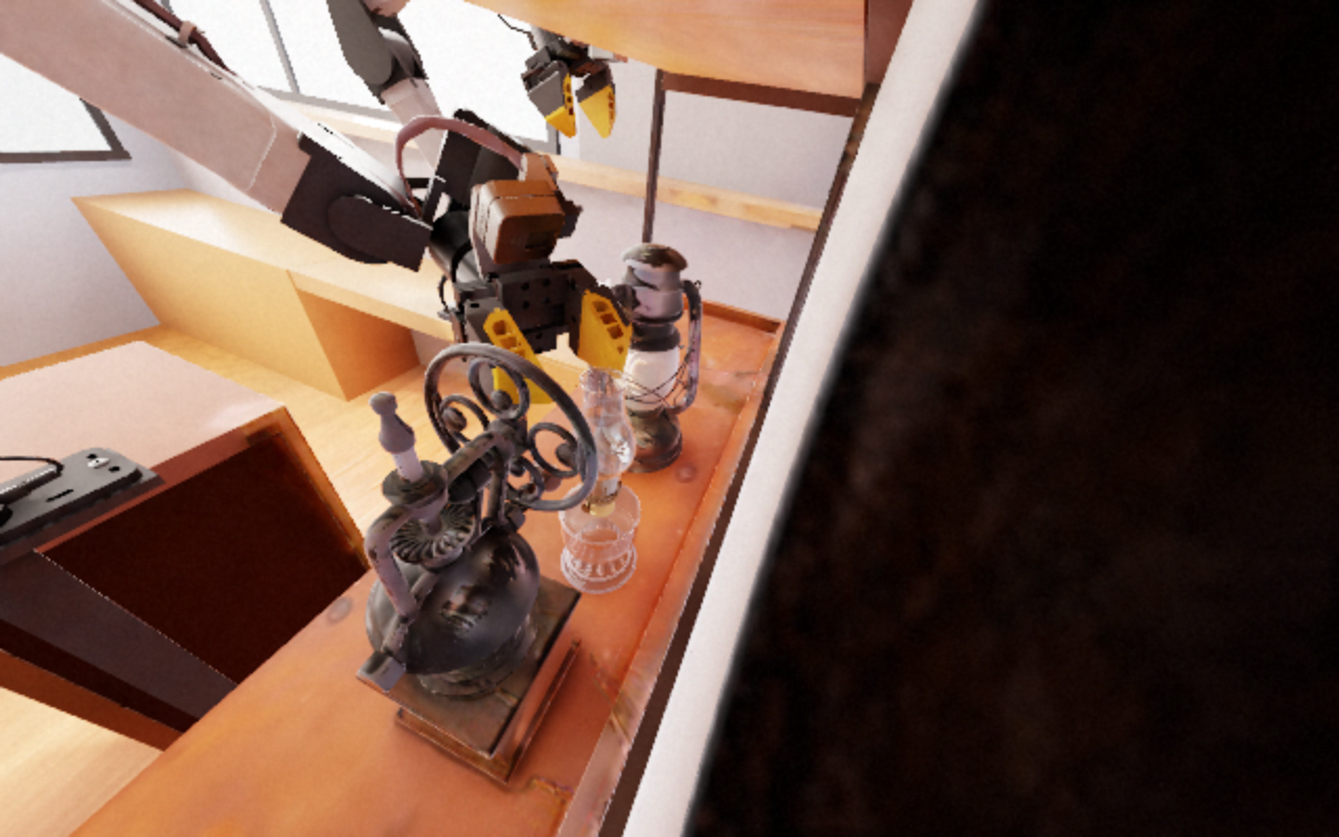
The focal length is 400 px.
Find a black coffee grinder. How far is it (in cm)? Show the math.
Pixel: (463, 662)
Edges: (468, 761), (487, 345)
Apparent span = sqrt((487 - 468)^2 + (761 - 345)^2) = 416 px
Actual span: about 21.2 cm
Depth = focal length * actual span / apparent span = 400 * 21.2 / 416 = 20.4 cm
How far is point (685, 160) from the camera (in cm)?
170.0
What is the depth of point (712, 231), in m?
1.624
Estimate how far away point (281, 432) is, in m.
0.949
